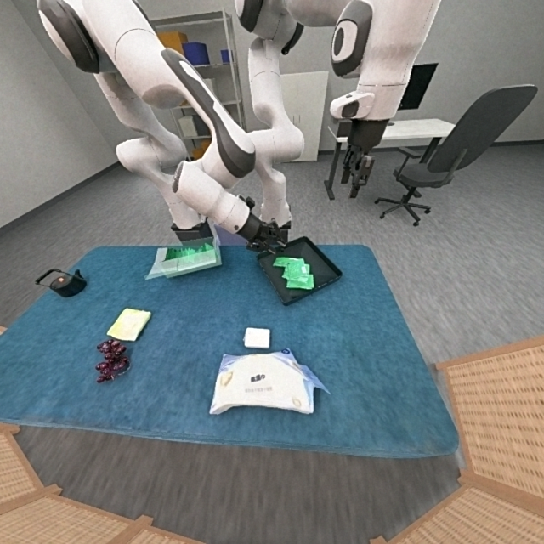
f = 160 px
the black kettle @ x=76, y=284 range from camera (millimetres)	682
measured depth of the pale yellow tissue pack @ x=131, y=331 (millimetres)	552
depth to the black tray @ x=291, y=296 (millimetres)	623
the black tray @ x=291, y=296 distance from the black kettle @ x=76, y=284 (millimetres)	883
the small white tissue pack @ x=251, y=340 observed depth (millimetres)	514
estimated depth of the clear box @ x=197, y=260 (millimetres)	628
